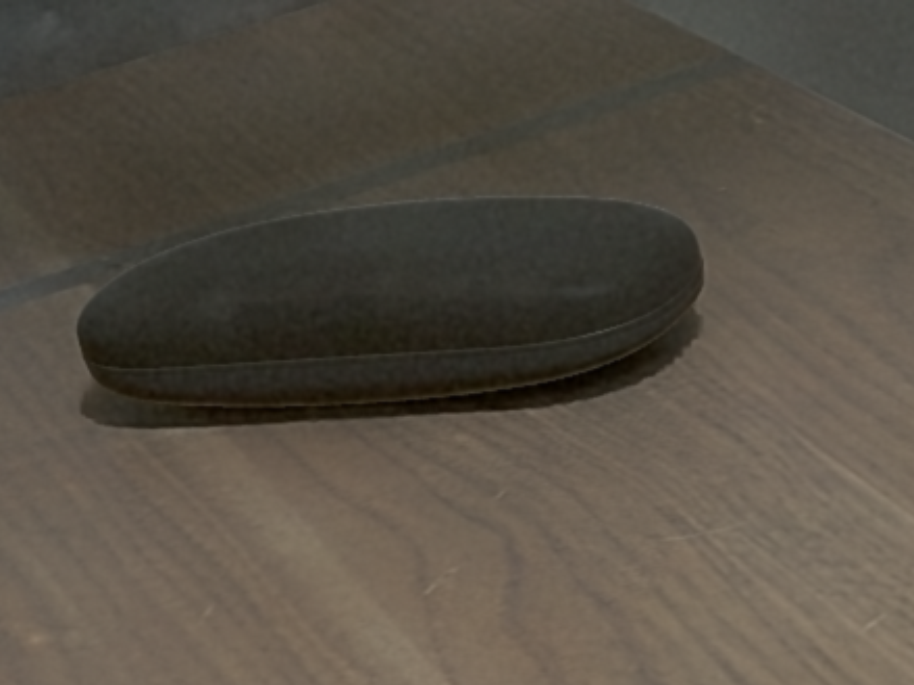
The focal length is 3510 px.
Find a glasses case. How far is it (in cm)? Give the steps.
Location: (340, 344)
Endpoints: (77, 327), (703, 275)
Apparent size = √((703 - 77)² + (327 - 275)²) = 628 px
True size ≈ 16.1 cm
Distance = focal length × true size / apparent size = 3510 × 16.1 / 628 = 90.0 cm
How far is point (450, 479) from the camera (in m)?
0.813
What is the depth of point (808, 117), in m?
1.003
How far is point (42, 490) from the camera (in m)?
0.862
